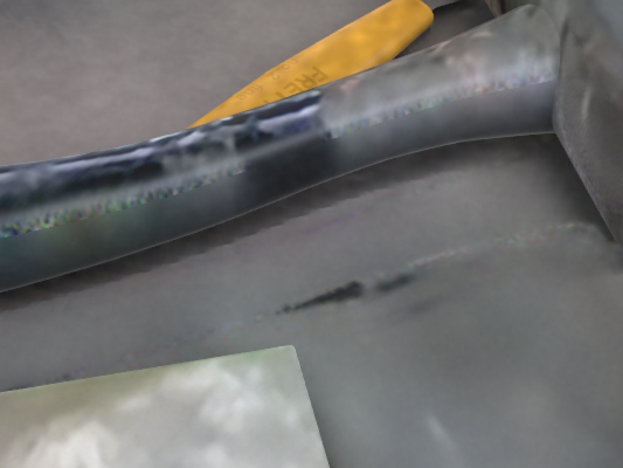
I'd like the distance from the camera to the point at (316, 467). Round it. Answer in a sentence. From the viewpoint of this photo, the point at (316, 467) is 43 cm away.
Please tell me the depth of the point at (77, 206) as seen from the camera. Round it. Answer in a sentence. The camera is separated from the point at (77, 206) by 46 cm.
What's the depth of the point at (159, 438) in this frame? Round it. Answer in a sentence. The range from the camera to the point at (159, 438) is 43 cm.
I want to know how far the point at (159, 438) is from the point at (39, 235). Round it. Answer in a sentence. The real-world distance between the point at (159, 438) and the point at (39, 235) is approximately 5 cm.
How far away does the point at (246, 432) sit from the point where this was shot? Round it. Answer in a sentence. In this image, the depth of the point at (246, 432) is roughly 43 cm.
